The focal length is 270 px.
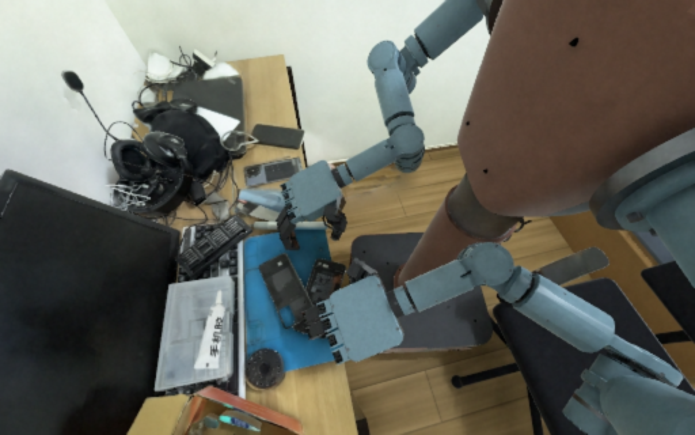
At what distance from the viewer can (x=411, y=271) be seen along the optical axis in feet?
2.898

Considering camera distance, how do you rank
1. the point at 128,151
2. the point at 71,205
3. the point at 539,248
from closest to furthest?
the point at 71,205 → the point at 128,151 → the point at 539,248

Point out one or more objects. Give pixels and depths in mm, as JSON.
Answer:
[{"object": "dark grey laptop", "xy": [231, 105], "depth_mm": 837}, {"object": "black cloth bag", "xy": [198, 127], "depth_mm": 756}, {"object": "black headset", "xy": [168, 144], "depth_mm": 666}, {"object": "translucent plastic box", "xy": [182, 299], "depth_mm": 520}]

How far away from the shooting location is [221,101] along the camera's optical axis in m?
0.845

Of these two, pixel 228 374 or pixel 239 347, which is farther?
pixel 239 347

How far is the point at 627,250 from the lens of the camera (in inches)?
47.79

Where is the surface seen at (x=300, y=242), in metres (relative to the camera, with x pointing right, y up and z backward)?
(-0.115, -0.061, -0.655)

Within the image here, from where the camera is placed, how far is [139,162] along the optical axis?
67.9cm

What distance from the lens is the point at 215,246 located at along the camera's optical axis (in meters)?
0.599

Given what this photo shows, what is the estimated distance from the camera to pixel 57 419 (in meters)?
0.355

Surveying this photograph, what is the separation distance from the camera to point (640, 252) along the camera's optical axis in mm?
1180

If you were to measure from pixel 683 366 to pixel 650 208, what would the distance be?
1.538 m

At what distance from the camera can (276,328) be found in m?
0.557

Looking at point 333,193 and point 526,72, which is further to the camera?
point 333,193

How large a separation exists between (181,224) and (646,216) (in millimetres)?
814

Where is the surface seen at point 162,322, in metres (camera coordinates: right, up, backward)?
(-0.359, -0.204, -0.519)

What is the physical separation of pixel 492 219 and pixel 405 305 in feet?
0.807

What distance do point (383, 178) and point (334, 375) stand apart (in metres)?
1.336
